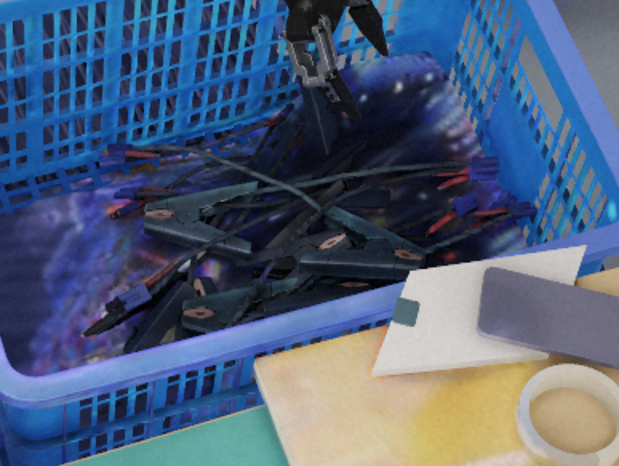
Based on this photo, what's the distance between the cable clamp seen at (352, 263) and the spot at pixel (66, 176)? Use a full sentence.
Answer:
The estimated distance from the spot at pixel (66, 176) to the cable clamp seen at (352, 263) is 0.36 m.
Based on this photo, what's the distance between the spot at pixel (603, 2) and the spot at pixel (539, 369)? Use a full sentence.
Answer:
The estimated distance from the spot at pixel (539, 369) to the spot at pixel (603, 2) is 1.36 m.
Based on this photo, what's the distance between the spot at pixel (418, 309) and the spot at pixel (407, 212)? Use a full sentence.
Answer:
The estimated distance from the spot at pixel (407, 212) to the spot at pixel (418, 309) is 0.43 m.
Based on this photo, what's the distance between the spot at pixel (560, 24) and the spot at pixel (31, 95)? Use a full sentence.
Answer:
The estimated distance from the spot at pixel (31, 95) to the spot at pixel (560, 24) is 0.54 m.
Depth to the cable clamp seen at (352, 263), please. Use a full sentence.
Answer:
The range from the camera to the cable clamp seen at (352, 263) is 2.17 m.
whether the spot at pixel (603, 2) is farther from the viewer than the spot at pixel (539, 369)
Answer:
yes
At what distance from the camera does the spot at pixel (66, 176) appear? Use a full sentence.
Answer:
The distance from the camera to the spot at pixel (66, 176) comes out to 2.34 m.
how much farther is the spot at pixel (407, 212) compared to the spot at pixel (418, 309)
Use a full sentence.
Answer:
Taking the spot at pixel (418, 309) as the reference, the spot at pixel (407, 212) is farther away by 0.42 m.
